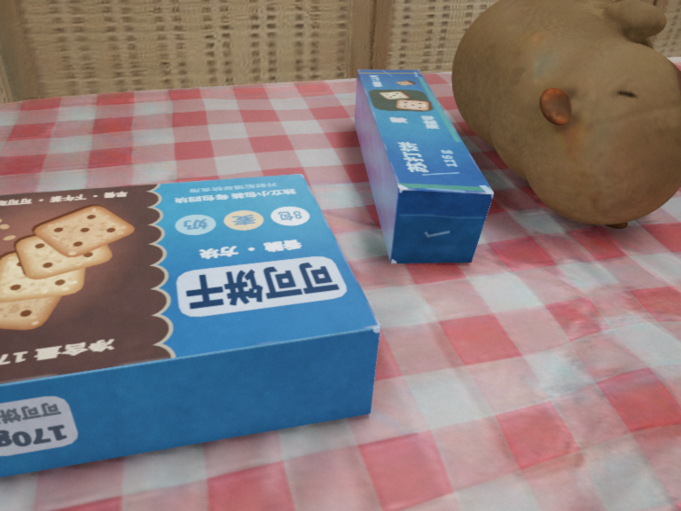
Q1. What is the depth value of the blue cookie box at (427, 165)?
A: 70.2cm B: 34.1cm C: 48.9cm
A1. B

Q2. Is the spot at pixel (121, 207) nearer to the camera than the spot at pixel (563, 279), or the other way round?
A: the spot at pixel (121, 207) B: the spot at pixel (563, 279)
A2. A

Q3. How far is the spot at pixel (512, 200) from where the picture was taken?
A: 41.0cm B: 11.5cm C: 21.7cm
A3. A

